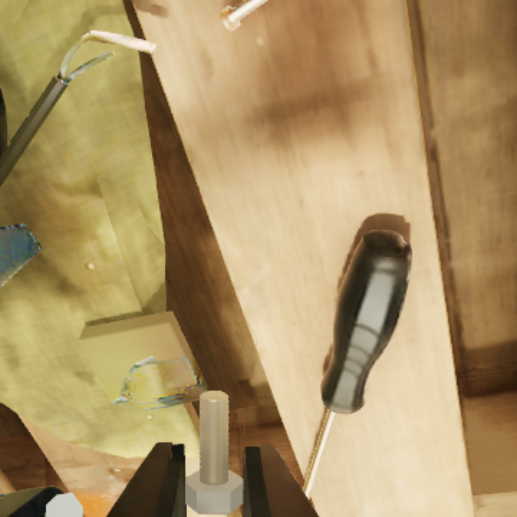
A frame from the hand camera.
### if the hand moves 110 millimeters straight ahead, does it still fall short of the small tan block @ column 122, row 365
Answer yes or no.
Yes.

### How close are the fingertips to the black handled screwdriver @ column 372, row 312, distance-wise?
~176 millimeters.

### What is the projected distance from the fingertips to the long screw @ column 233, row 15 along the approach direction?
~161 millimeters.

### Must the end effector translate rightward to align with the small tan block? Answer yes or no.
No.

### Determine the lateral and vertical displacement of the end effector required to align it with the long screw @ column 233, row 15 in the tool frame.
Right 6 millimeters, then up 56 millimeters.

